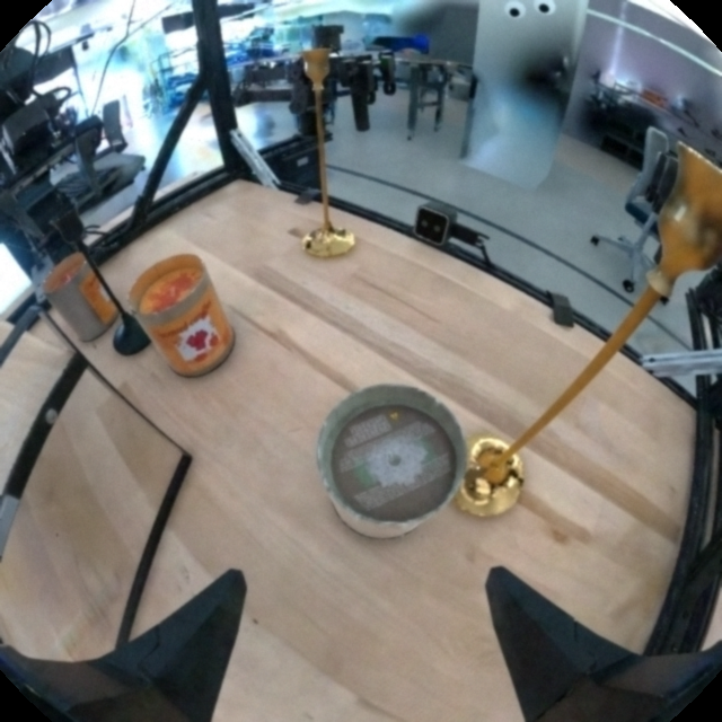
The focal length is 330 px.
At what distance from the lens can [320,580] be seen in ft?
0.62

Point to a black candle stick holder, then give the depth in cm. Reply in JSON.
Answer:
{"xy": [72, 230], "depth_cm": 19.1}

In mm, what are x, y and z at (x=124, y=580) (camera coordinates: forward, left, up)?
(172, 190, -177)

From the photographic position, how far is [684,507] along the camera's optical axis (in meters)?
0.19

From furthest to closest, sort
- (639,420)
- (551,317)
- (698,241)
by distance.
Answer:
(551,317), (639,420), (698,241)

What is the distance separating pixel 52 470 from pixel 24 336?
0.19 meters

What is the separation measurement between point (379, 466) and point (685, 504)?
0.34 meters

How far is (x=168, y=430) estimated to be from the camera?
25.3cm

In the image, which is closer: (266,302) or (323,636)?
(323,636)

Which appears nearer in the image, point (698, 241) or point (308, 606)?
point (698, 241)

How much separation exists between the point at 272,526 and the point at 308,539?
0.03 metres

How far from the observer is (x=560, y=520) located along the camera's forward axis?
20.6cm

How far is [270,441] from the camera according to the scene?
0.823ft

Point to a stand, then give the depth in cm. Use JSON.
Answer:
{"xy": [45, 384], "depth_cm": 10.7}

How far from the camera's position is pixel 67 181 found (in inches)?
23.98

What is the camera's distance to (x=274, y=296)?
13.65 inches

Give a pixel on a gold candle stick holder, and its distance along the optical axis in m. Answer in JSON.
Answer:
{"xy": [690, 244], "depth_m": 0.050}

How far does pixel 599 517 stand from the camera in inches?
7.99

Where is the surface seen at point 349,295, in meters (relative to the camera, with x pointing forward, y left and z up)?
(0.346, 0.013, 0.071)

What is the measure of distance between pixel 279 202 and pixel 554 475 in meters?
0.52

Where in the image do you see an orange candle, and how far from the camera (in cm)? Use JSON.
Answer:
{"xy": [207, 336], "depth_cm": 26.0}
